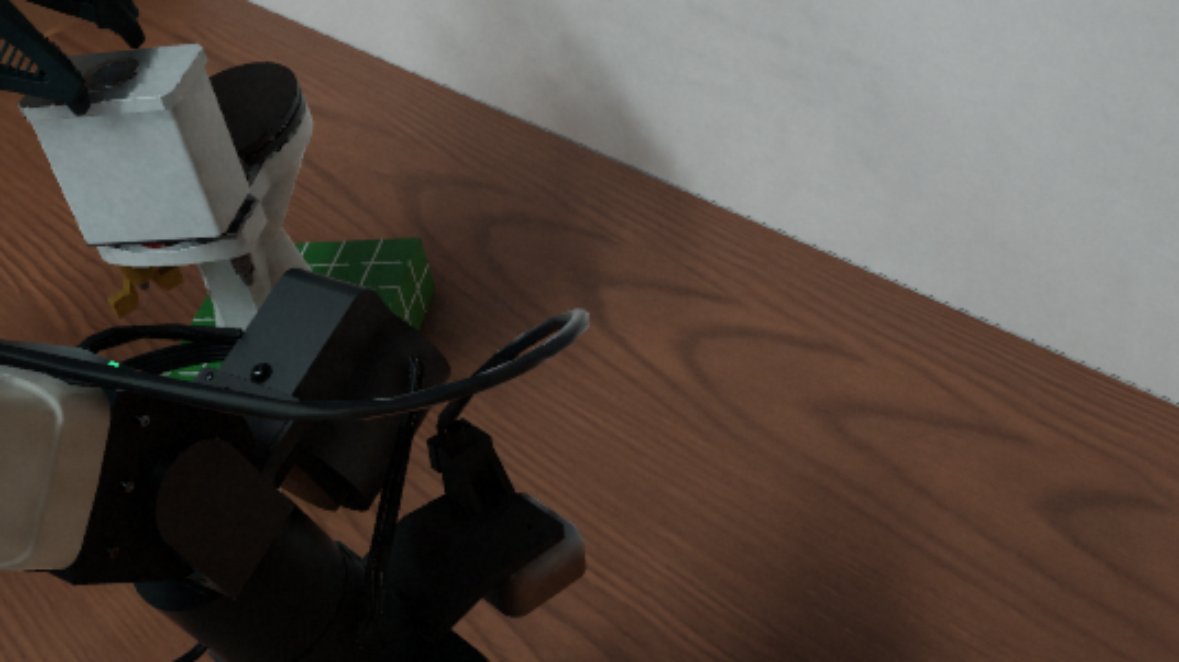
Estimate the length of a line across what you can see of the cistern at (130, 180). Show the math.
Physical size ≈ 8.9 cm
Edge pixels: (68, 200), (235, 149)
Size in pixels = √((235 − 68)² + (200 − 149)²) = 175 px
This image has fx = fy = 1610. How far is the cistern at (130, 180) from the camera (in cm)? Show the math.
Distance = focal length × physical size / size in pixels = 1610 × 8.9 / 175 = 81.9 cm
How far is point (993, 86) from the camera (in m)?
0.81
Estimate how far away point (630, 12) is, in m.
1.02
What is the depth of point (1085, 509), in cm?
78.5
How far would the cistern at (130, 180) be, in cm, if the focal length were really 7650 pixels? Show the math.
Distance = focal length × physical size / size in pixels = 7650 × 8.9 / 175 = 389.1 cm
